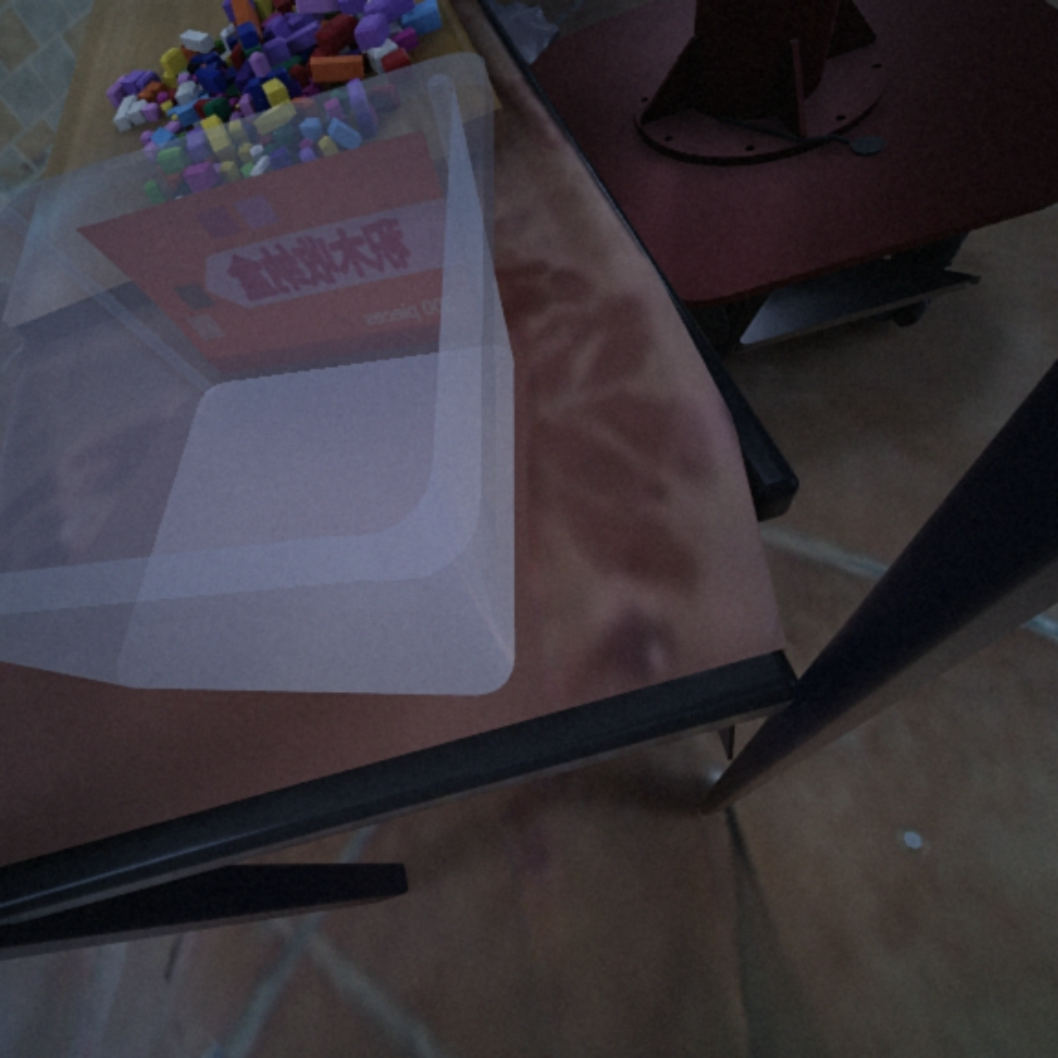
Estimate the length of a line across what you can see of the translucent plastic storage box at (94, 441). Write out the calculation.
Physical size ≈ 18.1 cm
Edge pixels: (94, 163), (94, 679)
Apparent size = 679 − 163 = 516 px
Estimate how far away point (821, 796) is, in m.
0.543
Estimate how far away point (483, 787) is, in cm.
19.4
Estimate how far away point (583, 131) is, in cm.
70.9
